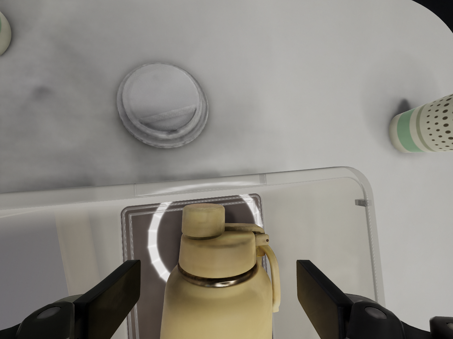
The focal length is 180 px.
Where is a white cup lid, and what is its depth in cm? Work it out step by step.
Location: (164, 108)
Opposite edges: (116, 105), (208, 105)
Apparent size = 208 - 116 = 92 px
Actual size ≈ 9.2 cm
Depth = focal length * actual size / apparent size = 180 * 9.2 / 92 = 18.0 cm
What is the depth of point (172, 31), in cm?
19.9
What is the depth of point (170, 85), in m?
0.177
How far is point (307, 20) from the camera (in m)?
0.240
